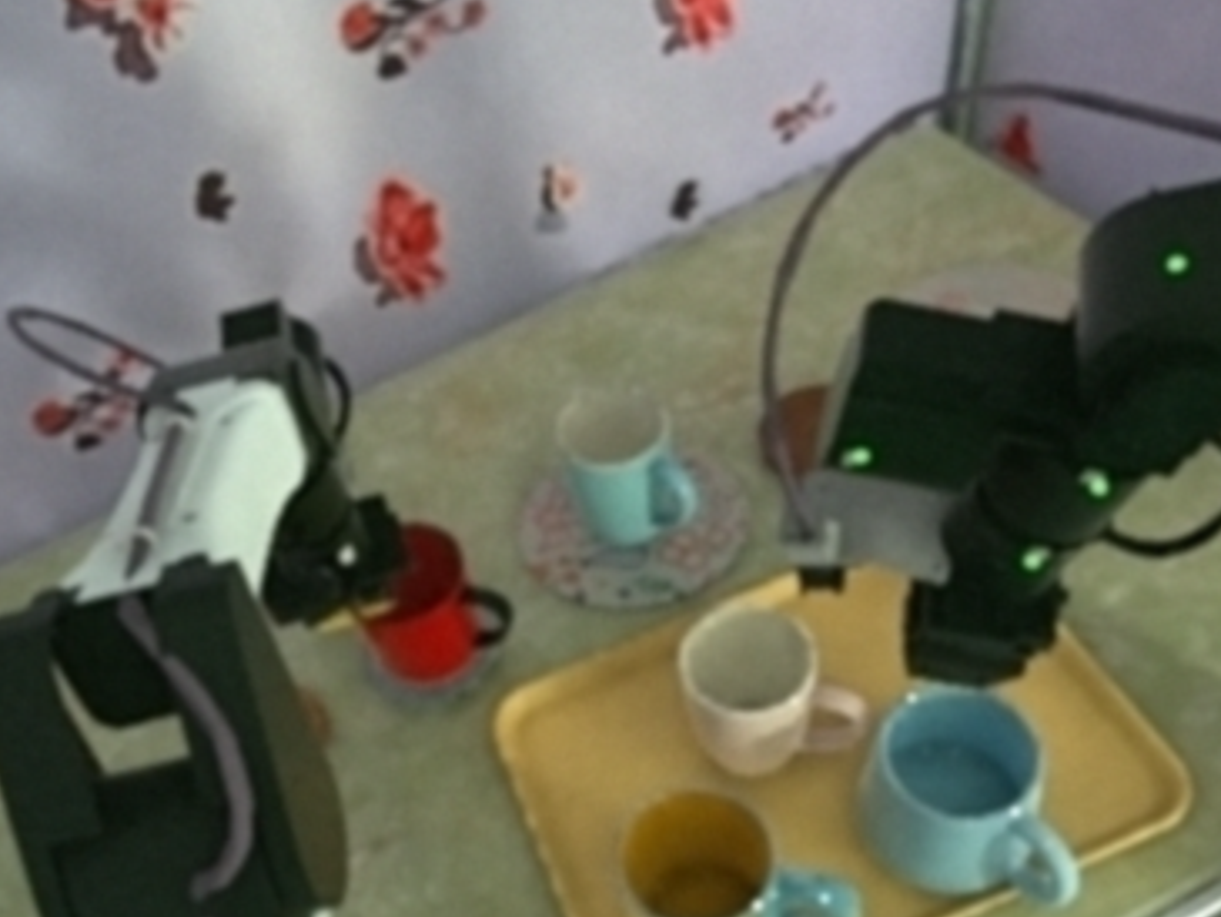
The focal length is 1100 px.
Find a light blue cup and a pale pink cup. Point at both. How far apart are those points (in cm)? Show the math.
Light blue cup: at (637, 473), depth: about 78.2 cm
Pale pink cup: at (737, 654), depth: about 71.9 cm
Gap in the image plane: about 13.8 cm
Depth gap = 78.2 - 71.9 = 6.3 cm
Straight-line distance = sqrt(gap in the image plane^2 + depth gap^2) = sqrt(13.8^2 + 6.3^2) = 15.2 cm
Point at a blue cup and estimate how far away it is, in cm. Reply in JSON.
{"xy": [961, 754], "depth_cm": 69.8}
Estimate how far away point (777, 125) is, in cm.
106.1
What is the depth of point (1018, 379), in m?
0.413
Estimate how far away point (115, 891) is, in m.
0.359
